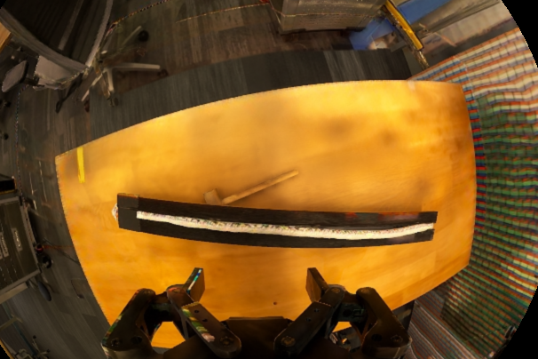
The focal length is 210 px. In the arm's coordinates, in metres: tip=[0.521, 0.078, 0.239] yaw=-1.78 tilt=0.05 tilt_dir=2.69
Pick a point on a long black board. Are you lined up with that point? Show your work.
Long black board: at (130, 210)
Where the gripper would land: (255, 220)
Gap right in the picture ≈ -0.234 m
Gap up in the picture ≈ 0.010 m
Picture right, in the arm's axes = (cos(yaw), sin(yaw)) = (cos(-1.78), sin(-1.78)) = (-0.208, -0.978)
Picture up, in the arm's axes = (-sin(yaw), cos(yaw)) = (0.978, -0.208)
Move = gap right × picture right + gap up × picture up = -0.234 × (-0.208, -0.978) + 0.010 × (0.978, -0.208) = (0.058, 0.227) m
Target = tip + move = (0.521, 0.078) + (0.058, 0.227) = (0.579, 0.305) m
Distance to move = √(0.058² + 0.227²) = 0.234 m
Lined up (within 0.02 m)? 0.234 ≥ 0.02, so no
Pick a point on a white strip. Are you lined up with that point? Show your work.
White strip: at (264, 227)
Where the gripper would land: (255, 220)
Gap right in the picture ≈ 0.014 m
Gap up in the picture ≈ -0.008 m
Picture right, in the arm's axes = (cos(yaw), sin(yaw)) = (cos(-1.78), sin(-1.78)) = (-0.208, -0.978)
Picture up, in the arm's axes = (-sin(yaw), cos(yaw)) = (0.978, -0.208)
Move = gap right × picture right + gap up × picture up = 0.014 × (-0.208, -0.978) + (-0.008) × (0.978, -0.208) = (-0.011, -0.012) m
Target = tip + move = (0.521, 0.078) + (-0.011, -0.012) = (0.510, 0.066) m
Distance to move = √((-0.011)² + (-0.012)²) = 0.016 m
Lined up (within 0.02 m)? 0.016 < 0.02, so yes
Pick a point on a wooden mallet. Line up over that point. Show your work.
Wooden mallet: at (212, 197)
Where the gripper would land: (255, 220)
Gap right in the picture ≈ -0.076 m
Gap up in the picture ≈ 0.032 m
Picture right, in the arm's axes = (cos(yaw), sin(yaw)) = (cos(-1.78), sin(-1.78)) = (-0.208, -0.978)
Picture up, in the arm's axes = (-sin(yaw), cos(yaw)) = (0.978, -0.208)
Move = gap right × picture right + gap up × picture up = -0.076 × (-0.208, -0.978) + 0.032 × (0.978, -0.208) = (0.047, 0.068) m
Target = tip + move = (0.521, 0.078) + (0.047, 0.068) = (0.568, 0.146) m
Distance to move = √(0.047² + 0.068²) = 0.083 m
Lined up before the move (within 0.02 m)? 0.083 ≥ 0.02, so no
